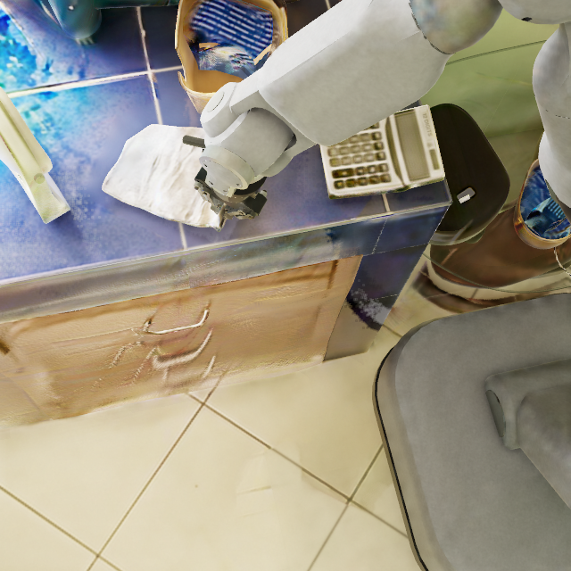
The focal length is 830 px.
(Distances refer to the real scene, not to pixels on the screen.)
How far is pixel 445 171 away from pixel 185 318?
0.595 m

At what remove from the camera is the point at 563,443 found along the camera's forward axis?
1496mm

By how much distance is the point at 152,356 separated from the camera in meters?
1.614

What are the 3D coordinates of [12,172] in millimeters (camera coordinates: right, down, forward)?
(-392, -162, 1197)

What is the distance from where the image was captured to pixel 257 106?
2.664ft

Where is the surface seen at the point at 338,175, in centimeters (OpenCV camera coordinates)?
(7.8, -16.1, 121.6)

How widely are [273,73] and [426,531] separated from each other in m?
1.184

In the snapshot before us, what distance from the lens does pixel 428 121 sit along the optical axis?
4.045 ft

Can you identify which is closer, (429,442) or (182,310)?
(182,310)

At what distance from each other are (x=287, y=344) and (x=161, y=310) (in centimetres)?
47.4

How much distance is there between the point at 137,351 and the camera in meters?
1.566

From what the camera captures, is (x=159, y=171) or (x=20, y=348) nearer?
(x=159, y=171)

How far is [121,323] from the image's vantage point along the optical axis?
136.5 centimetres

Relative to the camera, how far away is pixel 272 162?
2.789 ft

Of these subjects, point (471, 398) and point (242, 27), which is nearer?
point (242, 27)

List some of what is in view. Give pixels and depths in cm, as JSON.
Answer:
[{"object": "light brown panel", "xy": [262, 321], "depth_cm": 157.4}, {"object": "small white desk fan", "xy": [21, 159], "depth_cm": 101.7}, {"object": "basket", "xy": [543, 243], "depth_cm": 162.1}]

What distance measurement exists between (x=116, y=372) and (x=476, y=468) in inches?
29.51

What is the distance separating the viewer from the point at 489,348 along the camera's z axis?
176.4 centimetres
